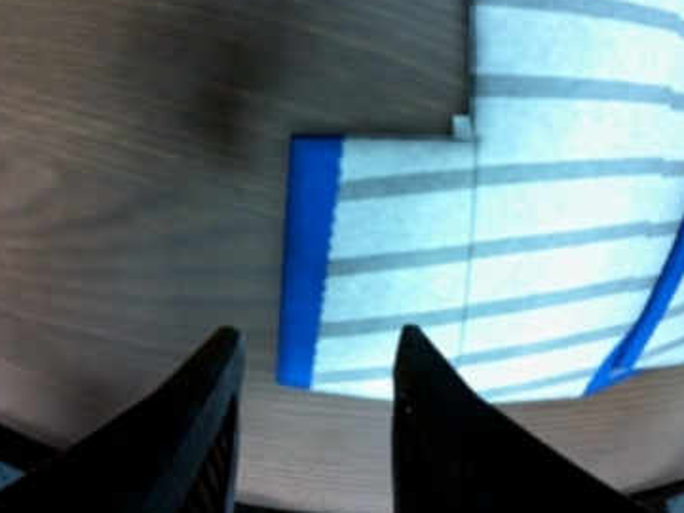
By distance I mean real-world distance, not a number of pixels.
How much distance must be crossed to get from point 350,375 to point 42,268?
0.427 feet

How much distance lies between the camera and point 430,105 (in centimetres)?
11.1

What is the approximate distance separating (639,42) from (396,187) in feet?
0.310

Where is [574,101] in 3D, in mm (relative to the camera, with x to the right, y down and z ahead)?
(71, -45, 106)

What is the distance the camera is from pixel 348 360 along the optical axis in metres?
0.155

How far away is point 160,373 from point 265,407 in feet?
0.160

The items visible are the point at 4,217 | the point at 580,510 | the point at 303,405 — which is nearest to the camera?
the point at 580,510

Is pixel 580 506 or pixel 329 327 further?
pixel 329 327

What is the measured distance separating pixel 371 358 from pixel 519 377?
0.233 ft

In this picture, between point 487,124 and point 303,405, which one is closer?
point 487,124

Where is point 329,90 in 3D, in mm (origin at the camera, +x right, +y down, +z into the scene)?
(-3, -46, 107)

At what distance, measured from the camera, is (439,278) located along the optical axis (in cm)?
13.6

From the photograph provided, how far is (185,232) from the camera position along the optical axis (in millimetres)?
129

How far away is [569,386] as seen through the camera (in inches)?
6.99

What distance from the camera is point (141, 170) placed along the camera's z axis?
0.116 metres

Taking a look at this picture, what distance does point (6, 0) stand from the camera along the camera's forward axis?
8.1 centimetres

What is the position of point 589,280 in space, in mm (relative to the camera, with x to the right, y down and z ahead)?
(97, 11, 142)

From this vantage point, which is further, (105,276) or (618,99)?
(105,276)

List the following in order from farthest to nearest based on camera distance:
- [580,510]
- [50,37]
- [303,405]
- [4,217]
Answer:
[303,405], [4,217], [50,37], [580,510]

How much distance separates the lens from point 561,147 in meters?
0.113

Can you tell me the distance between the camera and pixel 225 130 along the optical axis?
0.366 ft

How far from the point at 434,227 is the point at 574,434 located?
0.623 ft

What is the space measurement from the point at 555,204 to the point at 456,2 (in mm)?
71
